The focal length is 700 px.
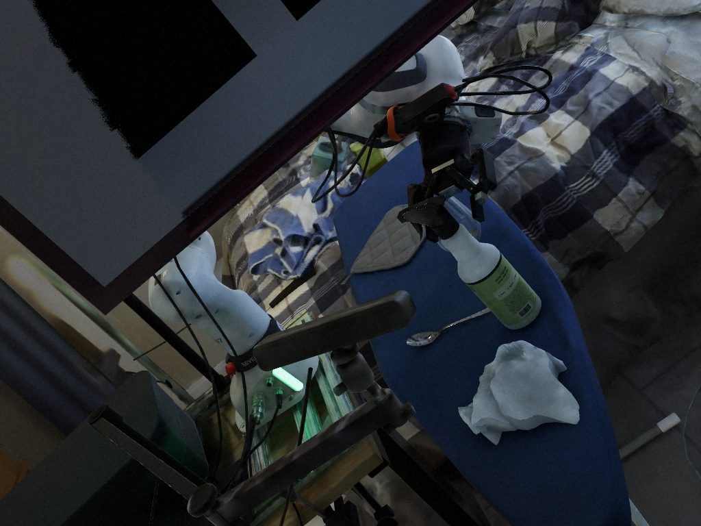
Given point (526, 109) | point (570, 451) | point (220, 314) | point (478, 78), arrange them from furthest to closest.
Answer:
point (526, 109) → point (220, 314) → point (478, 78) → point (570, 451)

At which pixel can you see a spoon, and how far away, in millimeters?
(423, 339), 1203 millimeters

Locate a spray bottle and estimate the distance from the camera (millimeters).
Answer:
(499,290), 1012 millimeters

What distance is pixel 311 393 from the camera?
1500mm

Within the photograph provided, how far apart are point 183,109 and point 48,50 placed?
0.303 feet

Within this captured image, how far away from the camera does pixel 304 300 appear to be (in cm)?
203.9

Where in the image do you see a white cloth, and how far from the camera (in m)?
(530, 398), 0.894 m

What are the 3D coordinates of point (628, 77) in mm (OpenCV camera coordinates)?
(719, -481, 1820)

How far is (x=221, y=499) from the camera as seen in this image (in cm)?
77.3

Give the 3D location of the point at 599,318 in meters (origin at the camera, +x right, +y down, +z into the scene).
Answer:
(0.715, 0.160, 2.022)

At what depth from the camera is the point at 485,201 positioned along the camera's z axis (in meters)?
1.00

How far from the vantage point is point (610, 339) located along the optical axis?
6.710 feet

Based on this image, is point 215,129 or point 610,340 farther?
point 610,340

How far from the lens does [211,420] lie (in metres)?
1.71

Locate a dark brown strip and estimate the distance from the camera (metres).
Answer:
(277, 298), 2.147 metres

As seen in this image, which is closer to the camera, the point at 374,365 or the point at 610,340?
the point at 374,365

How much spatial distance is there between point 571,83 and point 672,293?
66.9 cm

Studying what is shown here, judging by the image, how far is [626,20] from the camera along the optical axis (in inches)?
80.28

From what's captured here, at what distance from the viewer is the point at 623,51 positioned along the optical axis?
6.195 ft

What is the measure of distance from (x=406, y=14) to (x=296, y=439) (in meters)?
1.07

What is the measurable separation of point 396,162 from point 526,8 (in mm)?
896
